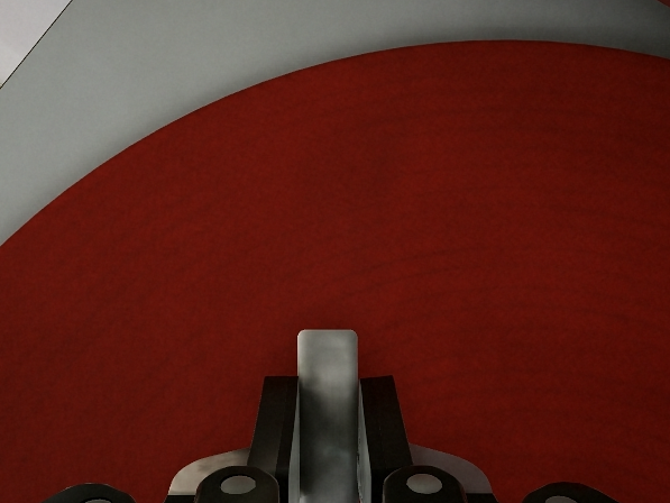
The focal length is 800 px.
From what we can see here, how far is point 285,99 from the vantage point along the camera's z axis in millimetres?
211

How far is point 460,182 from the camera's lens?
209mm

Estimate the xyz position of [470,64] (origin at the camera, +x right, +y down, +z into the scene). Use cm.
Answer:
(3.6, -5.0, 21.4)

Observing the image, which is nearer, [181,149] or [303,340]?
[303,340]

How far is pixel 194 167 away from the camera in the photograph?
20.7 cm

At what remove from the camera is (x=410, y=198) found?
208 millimetres

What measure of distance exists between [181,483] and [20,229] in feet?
0.35

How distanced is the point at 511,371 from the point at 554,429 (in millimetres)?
18

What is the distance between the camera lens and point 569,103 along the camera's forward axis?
21.3 cm

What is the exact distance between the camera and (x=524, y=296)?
205mm

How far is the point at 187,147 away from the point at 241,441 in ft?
0.25

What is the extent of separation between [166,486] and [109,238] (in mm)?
64

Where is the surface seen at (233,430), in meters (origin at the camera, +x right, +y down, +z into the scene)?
(-0.025, 0.044, 0.197)

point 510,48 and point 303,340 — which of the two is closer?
point 303,340

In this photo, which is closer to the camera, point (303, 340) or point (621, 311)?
point (303, 340)

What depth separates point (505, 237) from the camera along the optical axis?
207 millimetres

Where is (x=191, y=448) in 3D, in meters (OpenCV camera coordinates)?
(-0.035, 0.048, 0.196)

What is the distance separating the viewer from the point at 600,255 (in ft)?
0.68

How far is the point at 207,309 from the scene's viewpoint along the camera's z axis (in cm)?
20.2

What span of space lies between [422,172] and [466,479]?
3.93 inches

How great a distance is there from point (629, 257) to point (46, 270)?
14.9cm
